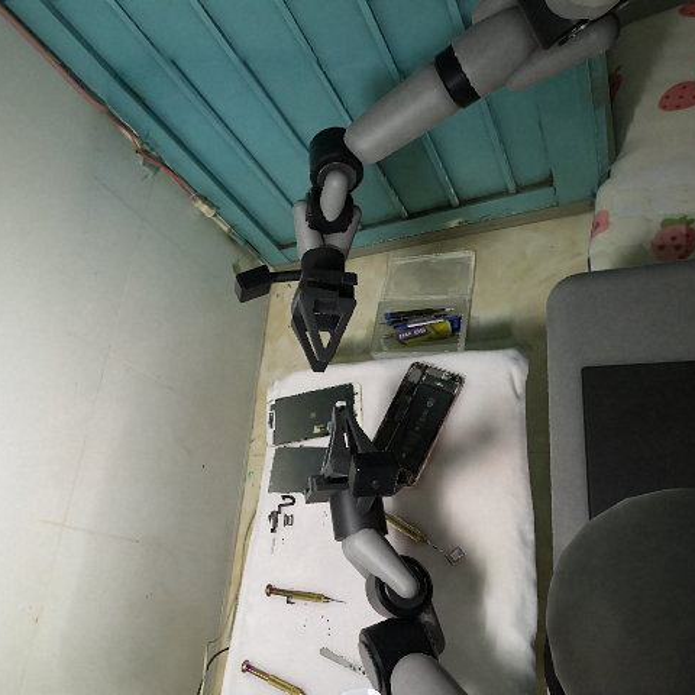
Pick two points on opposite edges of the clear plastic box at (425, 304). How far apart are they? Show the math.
Real span ≈ 16.1 cm
Edges: (385, 300), (468, 309)
Apparent span = √((468 − 385)² + (309 − 300)²) = 83 px
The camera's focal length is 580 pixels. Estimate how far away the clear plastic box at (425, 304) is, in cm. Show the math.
Depth = focal length × real span / apparent span = 580 × 16.1 / 83 = 112.5 cm
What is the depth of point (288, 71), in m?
0.86
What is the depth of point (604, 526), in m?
0.16
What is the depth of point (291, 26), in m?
0.79
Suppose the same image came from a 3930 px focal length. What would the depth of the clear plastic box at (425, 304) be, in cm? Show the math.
Depth = focal length × real span / apparent span = 3930 × 16.1 / 83 = 762.3 cm
